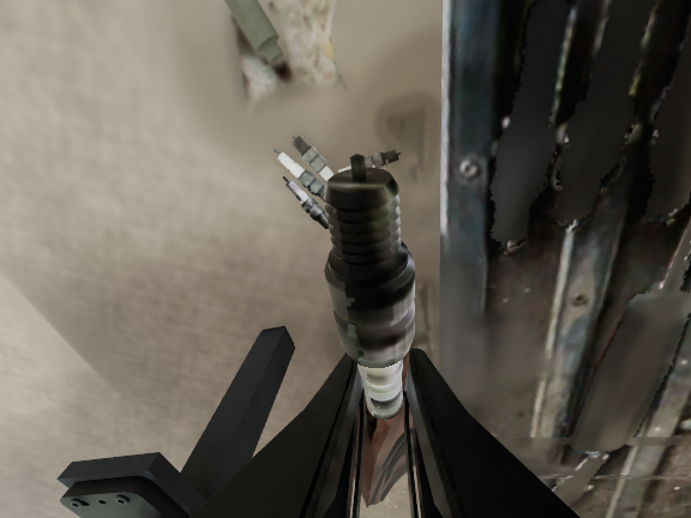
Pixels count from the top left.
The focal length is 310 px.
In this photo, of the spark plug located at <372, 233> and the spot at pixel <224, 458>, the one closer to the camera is the spark plug located at <372, 233>.
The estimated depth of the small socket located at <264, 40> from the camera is 11.3 inches.
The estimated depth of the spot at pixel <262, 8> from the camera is 11.2 inches.
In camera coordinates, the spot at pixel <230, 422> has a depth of 13.7 inches.
